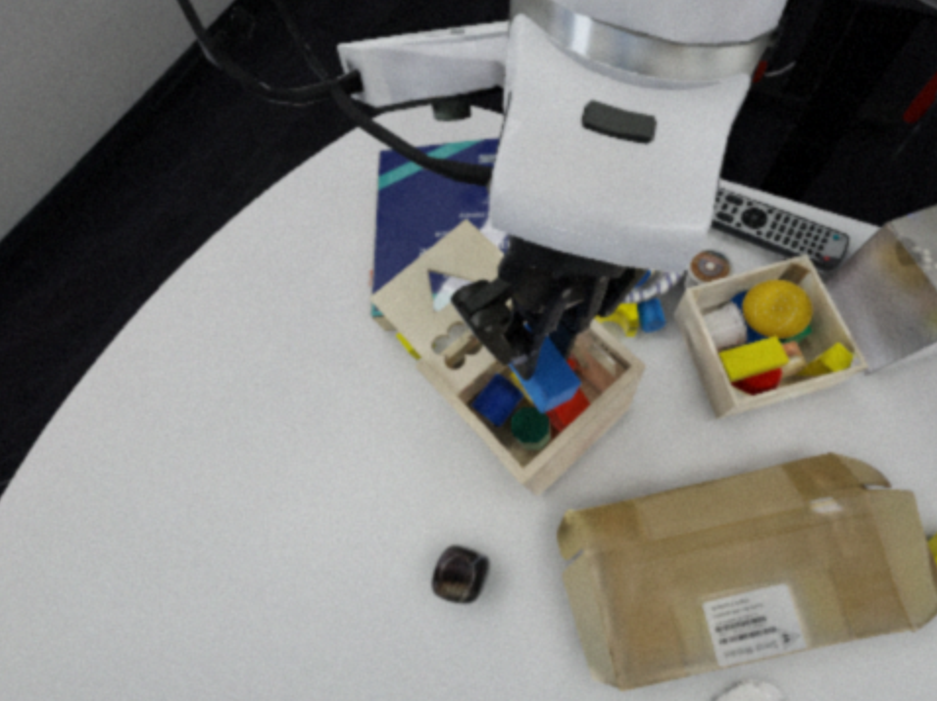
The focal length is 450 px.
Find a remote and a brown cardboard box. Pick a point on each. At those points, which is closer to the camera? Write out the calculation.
Remote: at (765, 233), depth ≈ 52.9 cm
Brown cardboard box: at (800, 535), depth ≈ 39.5 cm
Compare the depths: 39.5 < 52.9
Answer: brown cardboard box
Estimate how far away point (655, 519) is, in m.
0.42
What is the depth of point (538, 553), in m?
0.47
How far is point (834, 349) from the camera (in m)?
0.44
